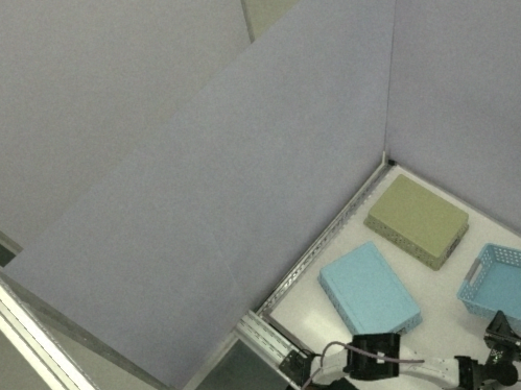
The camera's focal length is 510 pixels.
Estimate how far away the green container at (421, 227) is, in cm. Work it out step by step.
Actual size ≈ 29.5 cm
Edges: (381, 196), (457, 246)
Size in pixels = √((457 - 381)² + (246 - 196)²) = 91 px
Depth = focal length × actual size / size in pixels = 510 × 29.5 / 91 = 165.3 cm
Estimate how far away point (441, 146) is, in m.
1.638
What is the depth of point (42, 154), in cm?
151.2
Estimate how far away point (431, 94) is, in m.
1.489
